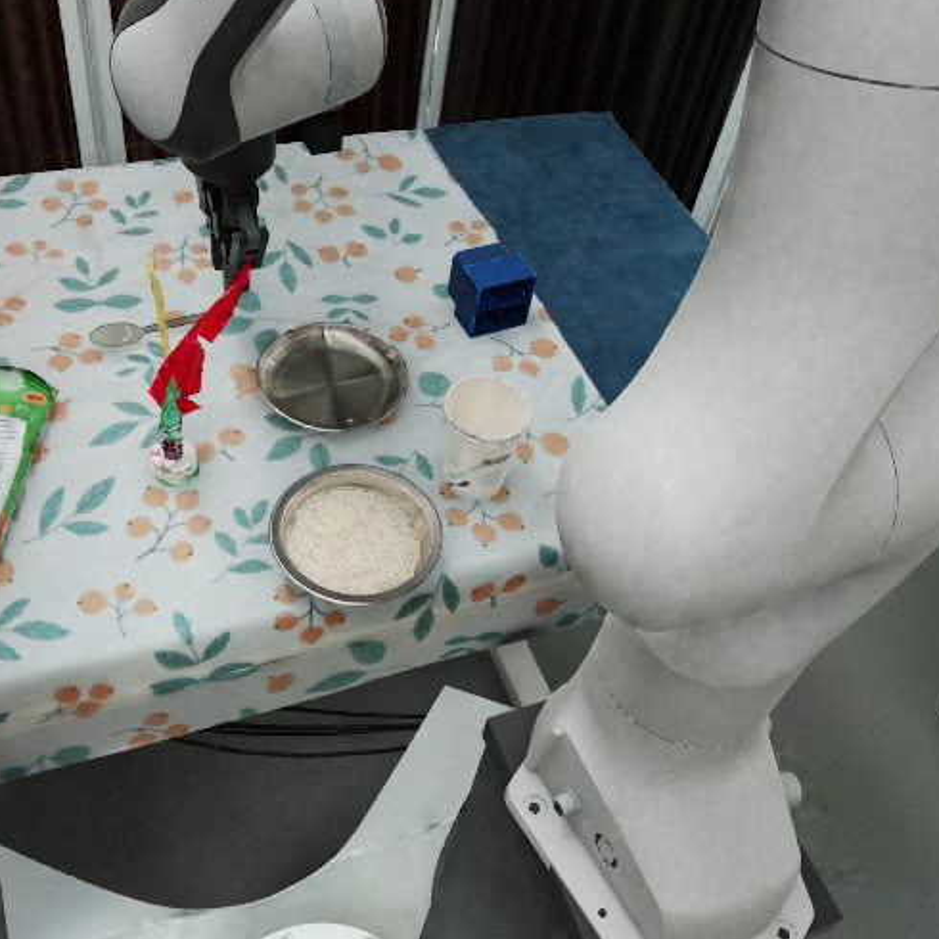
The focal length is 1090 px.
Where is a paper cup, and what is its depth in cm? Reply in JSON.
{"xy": [489, 407], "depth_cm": 92.4}
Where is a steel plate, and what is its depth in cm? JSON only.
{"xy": [355, 368], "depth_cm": 101.2}
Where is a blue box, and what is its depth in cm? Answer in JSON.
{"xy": [499, 292], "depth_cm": 104.5}
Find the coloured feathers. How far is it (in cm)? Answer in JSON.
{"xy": [167, 462], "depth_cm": 89.2}
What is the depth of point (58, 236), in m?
1.082
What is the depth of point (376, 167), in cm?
121.9
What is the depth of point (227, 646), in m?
0.827
